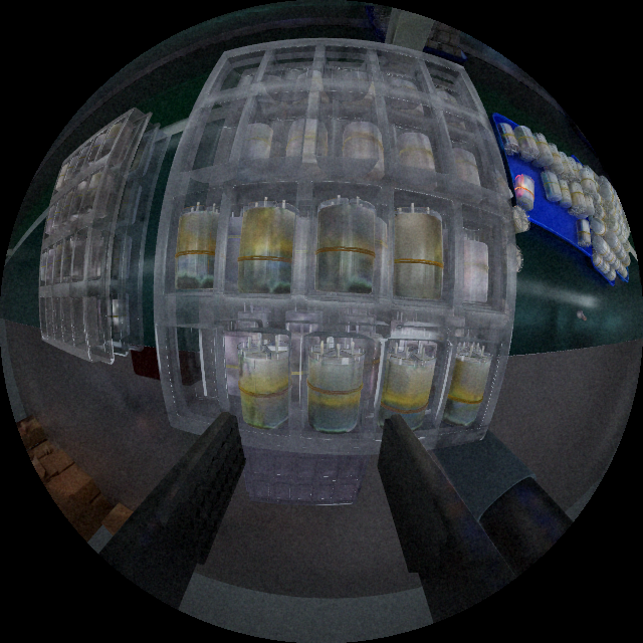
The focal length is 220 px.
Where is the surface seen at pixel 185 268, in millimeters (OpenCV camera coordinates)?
(-92, -36, 128)

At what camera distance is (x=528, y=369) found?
3.362 feet

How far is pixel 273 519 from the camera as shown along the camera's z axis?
1236mm

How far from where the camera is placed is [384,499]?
1173 mm

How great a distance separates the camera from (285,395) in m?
0.148

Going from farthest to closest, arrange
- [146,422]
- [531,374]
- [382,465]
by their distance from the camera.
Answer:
[146,422], [531,374], [382,465]

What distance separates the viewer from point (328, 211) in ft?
0.415

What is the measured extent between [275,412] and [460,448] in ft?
1.808

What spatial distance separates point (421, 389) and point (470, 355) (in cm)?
5.0

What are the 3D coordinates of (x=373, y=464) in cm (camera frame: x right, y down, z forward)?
(31.3, 86.5, 112.5)

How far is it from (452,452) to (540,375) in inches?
54.58

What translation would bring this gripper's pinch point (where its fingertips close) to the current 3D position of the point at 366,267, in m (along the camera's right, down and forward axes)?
(0.031, -0.079, 0.056)

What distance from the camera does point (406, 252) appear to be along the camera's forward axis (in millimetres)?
127

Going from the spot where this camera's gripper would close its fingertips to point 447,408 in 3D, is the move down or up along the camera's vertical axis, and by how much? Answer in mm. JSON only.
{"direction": "down", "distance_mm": 23}

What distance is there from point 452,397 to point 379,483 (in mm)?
1447

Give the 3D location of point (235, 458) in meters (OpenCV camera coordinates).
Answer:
(-0.031, 0.050, 0.066)

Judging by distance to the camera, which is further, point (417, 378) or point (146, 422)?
point (146, 422)

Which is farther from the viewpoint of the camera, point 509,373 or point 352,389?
point 509,373

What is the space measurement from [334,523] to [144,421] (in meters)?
1.644

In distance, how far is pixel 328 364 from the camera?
0.134 m

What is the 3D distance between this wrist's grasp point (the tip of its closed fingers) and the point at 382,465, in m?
0.028

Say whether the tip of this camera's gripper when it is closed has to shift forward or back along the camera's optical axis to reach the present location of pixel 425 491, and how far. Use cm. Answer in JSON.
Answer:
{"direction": "back", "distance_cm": 3.7}

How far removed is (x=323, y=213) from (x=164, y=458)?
6.530 ft

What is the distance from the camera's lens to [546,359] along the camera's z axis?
1.012m

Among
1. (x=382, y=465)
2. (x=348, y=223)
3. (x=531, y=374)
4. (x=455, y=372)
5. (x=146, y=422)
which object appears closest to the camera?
(x=382, y=465)

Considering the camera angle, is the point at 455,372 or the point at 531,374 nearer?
the point at 455,372

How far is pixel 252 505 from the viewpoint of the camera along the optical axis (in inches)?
47.92
